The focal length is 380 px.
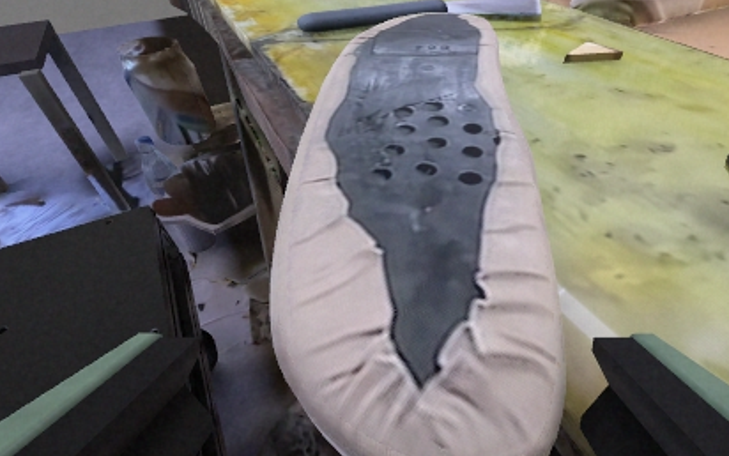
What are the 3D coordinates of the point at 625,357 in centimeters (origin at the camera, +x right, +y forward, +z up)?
(4.6, 6.1, -2.3)

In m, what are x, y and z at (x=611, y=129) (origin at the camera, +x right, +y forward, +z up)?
(0.123, 0.181, 0.048)

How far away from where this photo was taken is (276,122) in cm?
23.5

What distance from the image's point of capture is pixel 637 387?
54mm

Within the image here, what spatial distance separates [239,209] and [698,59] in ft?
2.246

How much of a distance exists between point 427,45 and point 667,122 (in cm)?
13.0

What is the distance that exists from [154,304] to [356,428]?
1.690 feet

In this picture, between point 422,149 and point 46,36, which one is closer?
point 422,149

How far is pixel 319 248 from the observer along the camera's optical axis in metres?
0.106

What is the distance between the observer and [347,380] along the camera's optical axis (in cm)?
7.6

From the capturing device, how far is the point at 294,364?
0.082m

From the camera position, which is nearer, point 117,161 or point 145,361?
point 145,361

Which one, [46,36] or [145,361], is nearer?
[145,361]

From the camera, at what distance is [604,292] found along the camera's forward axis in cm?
11.3

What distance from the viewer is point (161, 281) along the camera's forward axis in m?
0.543

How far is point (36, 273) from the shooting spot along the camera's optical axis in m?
0.575

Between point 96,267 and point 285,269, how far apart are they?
1.914 feet

